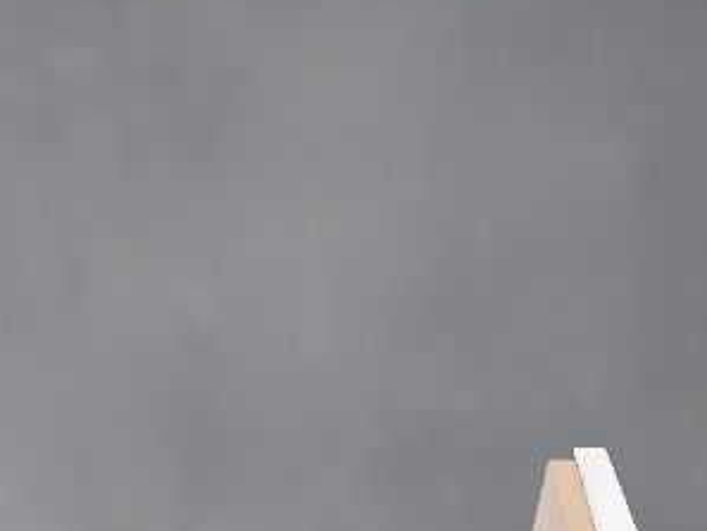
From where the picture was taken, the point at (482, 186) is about 1.13m away.
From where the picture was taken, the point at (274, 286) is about 1.11m away.
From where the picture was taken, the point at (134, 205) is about 1.09m away.
